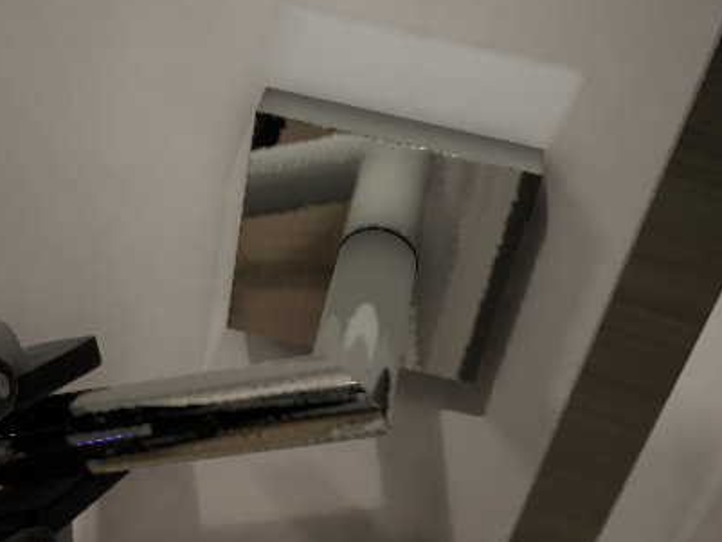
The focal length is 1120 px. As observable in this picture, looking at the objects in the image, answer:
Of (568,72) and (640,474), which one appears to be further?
(568,72)

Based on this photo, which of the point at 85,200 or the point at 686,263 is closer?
the point at 85,200

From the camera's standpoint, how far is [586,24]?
230 millimetres

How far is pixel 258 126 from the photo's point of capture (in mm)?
244

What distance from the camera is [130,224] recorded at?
0.921ft

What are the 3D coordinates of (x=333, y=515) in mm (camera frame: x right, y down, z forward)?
(-8, 74, 341)

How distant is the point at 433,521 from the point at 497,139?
5.33 inches

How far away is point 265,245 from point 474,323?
5.4 centimetres

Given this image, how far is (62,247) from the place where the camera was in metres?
0.289

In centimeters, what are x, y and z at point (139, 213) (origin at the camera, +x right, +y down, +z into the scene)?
(-5.5, -1.4, 27.8)

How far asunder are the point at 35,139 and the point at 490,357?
0.416 feet

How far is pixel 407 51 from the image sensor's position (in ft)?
0.786

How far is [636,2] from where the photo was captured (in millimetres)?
225

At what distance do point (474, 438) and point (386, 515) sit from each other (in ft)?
0.146

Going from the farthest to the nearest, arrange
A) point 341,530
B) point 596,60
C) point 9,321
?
point 341,530, point 9,321, point 596,60

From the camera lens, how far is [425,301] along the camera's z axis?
268mm

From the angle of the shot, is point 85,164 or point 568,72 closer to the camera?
point 568,72

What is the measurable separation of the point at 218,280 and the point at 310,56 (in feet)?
0.233

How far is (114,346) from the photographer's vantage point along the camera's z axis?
0.309 meters

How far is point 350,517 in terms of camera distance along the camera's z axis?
0.340m

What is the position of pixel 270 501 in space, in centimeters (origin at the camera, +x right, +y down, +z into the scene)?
(-2.7, 7.0, 34.1)

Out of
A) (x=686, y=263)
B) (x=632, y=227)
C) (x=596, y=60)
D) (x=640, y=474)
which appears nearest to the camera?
(x=640, y=474)

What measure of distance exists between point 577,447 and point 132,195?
4.293ft
